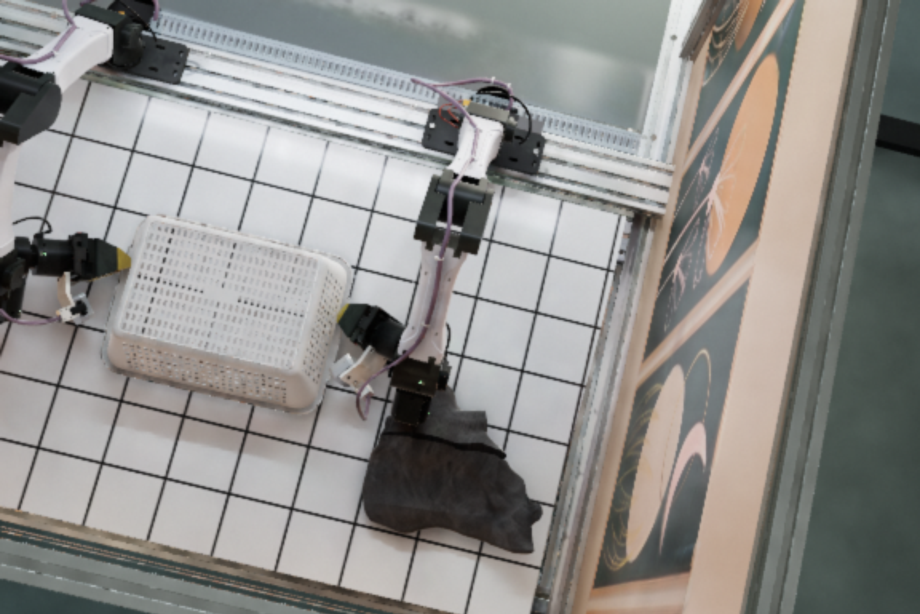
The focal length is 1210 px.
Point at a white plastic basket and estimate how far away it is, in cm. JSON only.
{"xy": [307, 397], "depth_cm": 185.6}
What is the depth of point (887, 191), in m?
2.913
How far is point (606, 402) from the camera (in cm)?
200.7
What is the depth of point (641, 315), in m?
2.000
